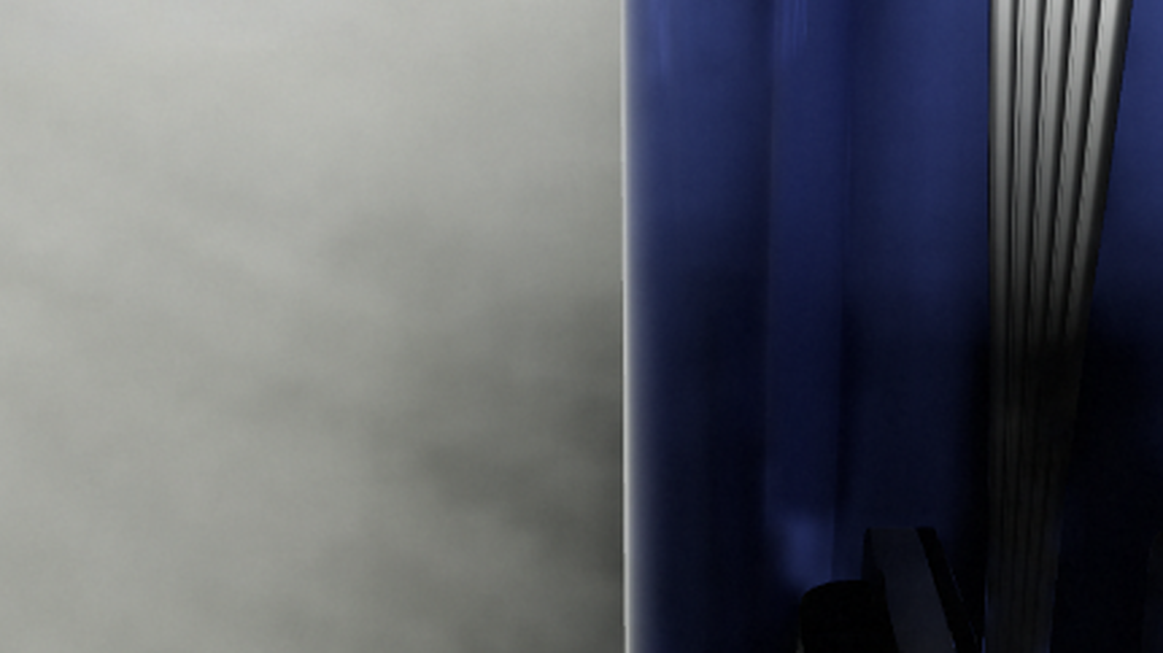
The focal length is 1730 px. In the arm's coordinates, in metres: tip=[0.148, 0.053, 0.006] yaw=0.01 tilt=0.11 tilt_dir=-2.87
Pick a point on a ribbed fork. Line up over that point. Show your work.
Ribbed fork: pixel (1042, 165)
Going straight down, the gripper lands at: (1030, 587)
Error right in the image ~ -0.002 m
Error up in the image ~ 0.043 m
Image right, in the arm's axes = (cos(yaw), sin(yaw)) = (cos(0.01), sin(0.01)) = (1.000, 0.010)
Image up, in the arm's axes = (-sin(yaw), cos(yaw)) = (-0.010, 1.000)
Move = error right * image right + error up * image up = -0.002 * (1.000, 0.010) + 0.043 * (-0.010, 1.000) = (-0.002, 0.043) m
Target = tip + move = (0.148, 0.053) + (-0.002, 0.043) = (0.146, 0.096) m
Distance to move = sqrt((-0.002)**2 + 0.043**2) = 0.043 m
Lined up already (within 0.02 m)? 0.043 >= 0.02, so no
